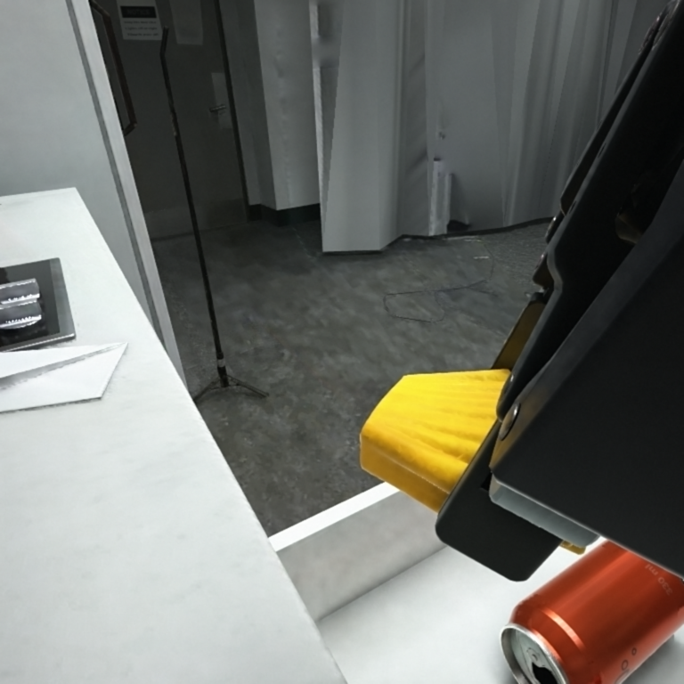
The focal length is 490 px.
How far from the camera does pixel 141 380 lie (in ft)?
1.29

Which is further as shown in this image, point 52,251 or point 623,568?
point 52,251

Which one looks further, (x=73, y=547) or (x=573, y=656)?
(x=573, y=656)

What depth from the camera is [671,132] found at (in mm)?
69

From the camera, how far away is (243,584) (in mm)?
226

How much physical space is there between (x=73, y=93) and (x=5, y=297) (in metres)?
0.97

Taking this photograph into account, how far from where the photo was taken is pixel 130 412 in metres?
0.35

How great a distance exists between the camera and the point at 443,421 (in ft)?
0.42

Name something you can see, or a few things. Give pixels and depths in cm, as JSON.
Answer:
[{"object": "light stand", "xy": [191, 208], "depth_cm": 160.5}, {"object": "hob knob", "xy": [10, 312], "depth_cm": 47.5}, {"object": "white envelope", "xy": [61, 367], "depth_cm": 41.3}, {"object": "fridge door", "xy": [148, 264], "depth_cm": 149.9}]

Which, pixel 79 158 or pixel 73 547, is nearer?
pixel 73 547

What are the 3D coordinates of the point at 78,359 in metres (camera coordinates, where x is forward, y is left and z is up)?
(0.424, 0.226, -0.015)

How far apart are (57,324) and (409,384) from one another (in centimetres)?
45.1

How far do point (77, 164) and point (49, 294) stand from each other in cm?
93.3

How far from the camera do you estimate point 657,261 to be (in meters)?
0.04

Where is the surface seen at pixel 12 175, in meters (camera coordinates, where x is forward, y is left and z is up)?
(1.250, 0.837, 0.421)

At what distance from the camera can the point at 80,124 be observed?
50.43 inches

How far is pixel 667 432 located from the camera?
0.150 feet

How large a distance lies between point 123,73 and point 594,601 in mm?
1516
